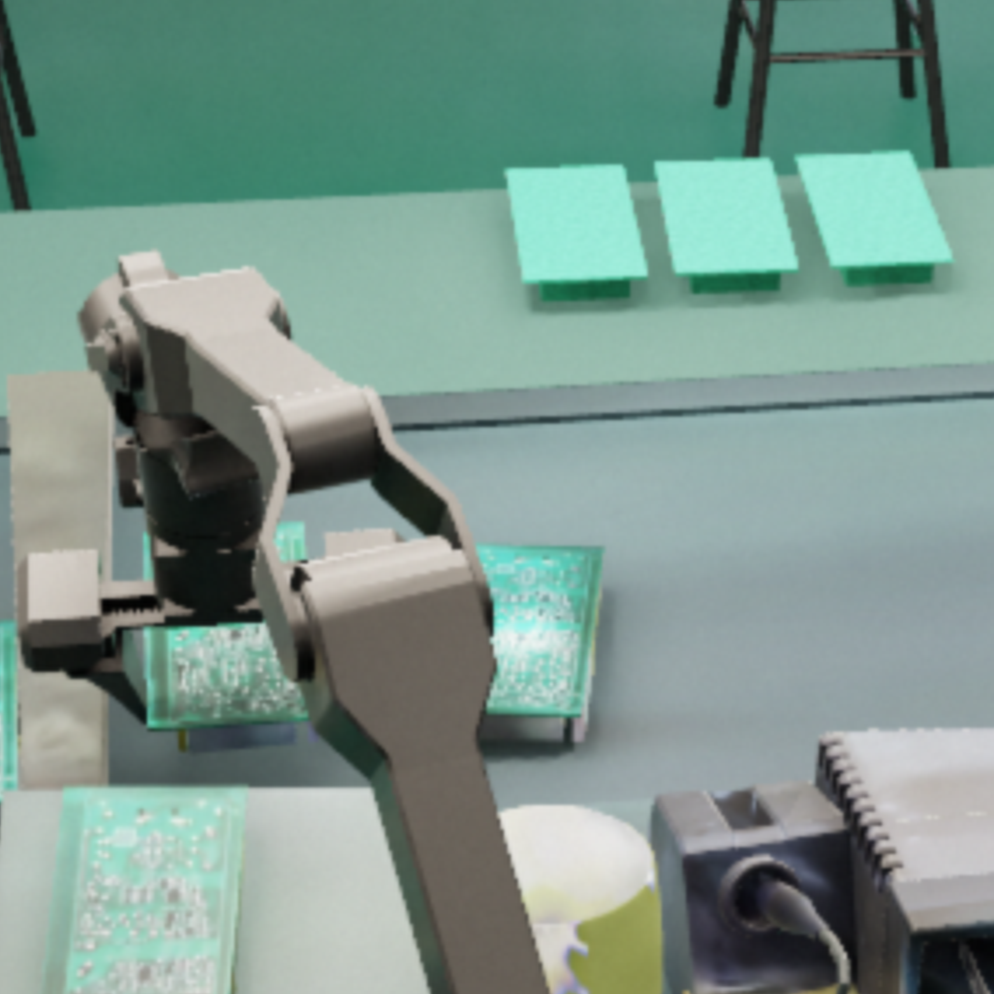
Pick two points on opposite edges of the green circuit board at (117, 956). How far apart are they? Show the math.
Physical span ~ 8.5 cm
Endpoints: (46, 951), (234, 966)
Span in pixels = sqrt((234 - 46)**2 + (966 - 951)**2) = 189 px
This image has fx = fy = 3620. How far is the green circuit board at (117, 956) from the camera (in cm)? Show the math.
Depth = focal length * physical span / span in pixels = 3620 * 8.5 / 189 = 162.8 cm
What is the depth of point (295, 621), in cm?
142.0
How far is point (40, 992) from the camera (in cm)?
164.1
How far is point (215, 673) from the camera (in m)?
1.829
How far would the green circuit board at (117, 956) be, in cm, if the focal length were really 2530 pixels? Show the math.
Depth = focal length * physical span / span in pixels = 2530 * 8.5 / 189 = 113.8 cm
